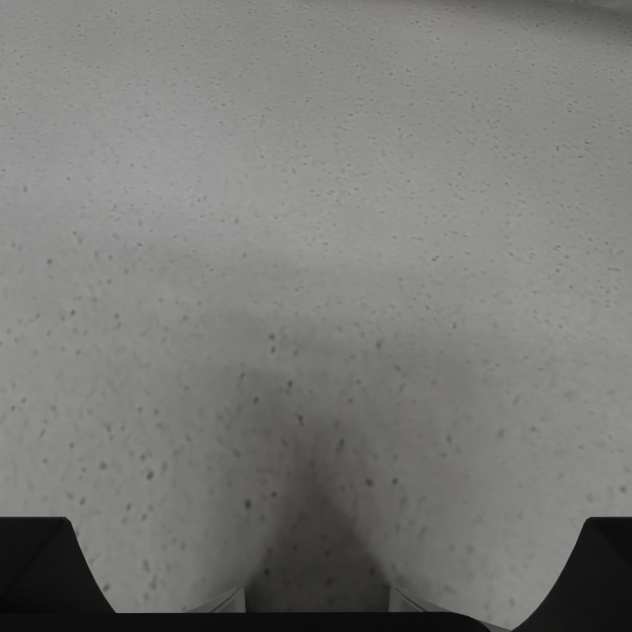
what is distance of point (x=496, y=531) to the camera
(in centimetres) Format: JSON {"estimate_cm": 15.2}
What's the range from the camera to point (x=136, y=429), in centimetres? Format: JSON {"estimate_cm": 16.7}
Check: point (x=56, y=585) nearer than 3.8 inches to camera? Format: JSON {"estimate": true}
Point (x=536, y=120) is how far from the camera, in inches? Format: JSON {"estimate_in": 9.2}
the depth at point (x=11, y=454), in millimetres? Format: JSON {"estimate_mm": 164}
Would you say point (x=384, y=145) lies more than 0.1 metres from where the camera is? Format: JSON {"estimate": true}
